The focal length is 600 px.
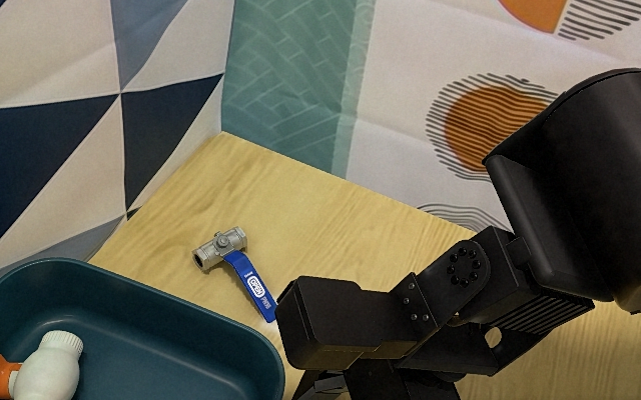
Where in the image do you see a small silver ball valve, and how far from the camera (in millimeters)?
(265, 303), 553 millimeters

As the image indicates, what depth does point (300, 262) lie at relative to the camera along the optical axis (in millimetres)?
605

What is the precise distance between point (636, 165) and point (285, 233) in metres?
0.39

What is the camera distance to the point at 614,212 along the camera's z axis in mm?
296

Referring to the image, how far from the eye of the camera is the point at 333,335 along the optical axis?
1.026 feet

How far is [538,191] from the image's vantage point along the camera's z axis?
36.5 centimetres

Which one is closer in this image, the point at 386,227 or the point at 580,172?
the point at 580,172

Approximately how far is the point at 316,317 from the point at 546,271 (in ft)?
0.41

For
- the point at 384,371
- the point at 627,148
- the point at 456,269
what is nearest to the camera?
the point at 627,148

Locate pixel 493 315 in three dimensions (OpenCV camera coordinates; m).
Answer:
(0.100, 0.067, 0.345)

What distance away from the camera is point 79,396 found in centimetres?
47.8

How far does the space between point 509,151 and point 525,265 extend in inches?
2.87

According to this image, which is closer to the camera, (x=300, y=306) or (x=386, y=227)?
(x=300, y=306)

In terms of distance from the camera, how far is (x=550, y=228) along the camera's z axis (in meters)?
0.34

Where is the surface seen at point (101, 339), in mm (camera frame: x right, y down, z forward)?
(-189, 121, 514)

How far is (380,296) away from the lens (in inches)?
14.02

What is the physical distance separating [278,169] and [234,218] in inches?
3.64

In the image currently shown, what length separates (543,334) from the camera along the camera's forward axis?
1.279 ft
